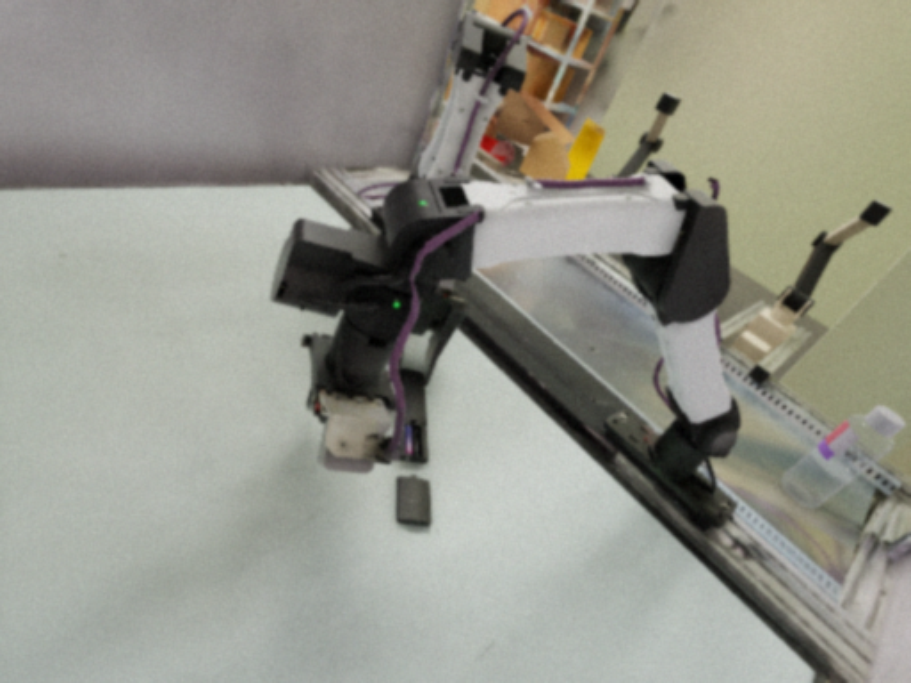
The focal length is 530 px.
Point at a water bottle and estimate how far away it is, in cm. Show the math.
Location: (815, 482)
Opposite edges: (790, 496), (896, 413)
Apparent span = sqrt((896 - 790)^2 + (496 - 413)^2) = 135 px
Real span: about 19.0 cm
Depth = focal length * real span / apparent span = 530 * 19.0 / 135 = 74.6 cm
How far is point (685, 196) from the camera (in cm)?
42.7
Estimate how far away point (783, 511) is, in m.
0.80
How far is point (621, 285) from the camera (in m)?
1.19
